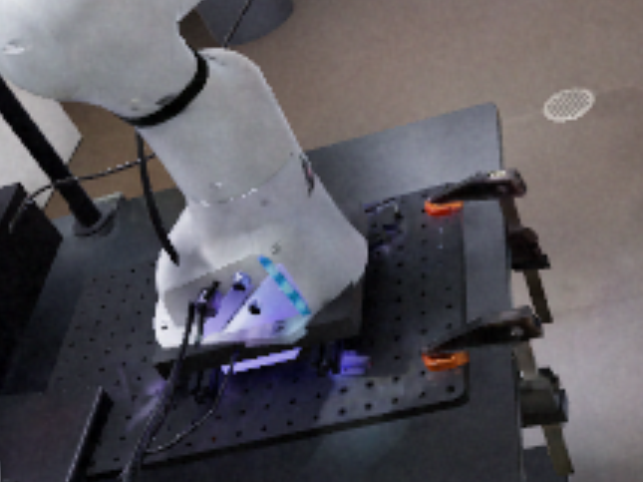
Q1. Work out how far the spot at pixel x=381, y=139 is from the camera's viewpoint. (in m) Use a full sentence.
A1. In camera coordinates, the spot at pixel x=381, y=139 has a depth of 1.20 meters.

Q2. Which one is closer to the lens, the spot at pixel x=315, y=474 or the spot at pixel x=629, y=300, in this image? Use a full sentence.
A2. Comparing the spot at pixel x=315, y=474 with the spot at pixel x=629, y=300, the nearer to the camera is the spot at pixel x=315, y=474.

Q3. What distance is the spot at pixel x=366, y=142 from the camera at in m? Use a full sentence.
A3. The camera depth at the spot at pixel x=366, y=142 is 1.21 meters.

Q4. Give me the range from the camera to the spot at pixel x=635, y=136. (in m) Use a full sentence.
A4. The distance between the lens and the spot at pixel x=635, y=136 is 2.23 meters.

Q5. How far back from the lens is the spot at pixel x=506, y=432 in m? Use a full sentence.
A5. The estimated depth of the spot at pixel x=506, y=432 from the camera is 0.80 meters.

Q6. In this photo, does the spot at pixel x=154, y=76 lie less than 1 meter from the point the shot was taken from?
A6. yes

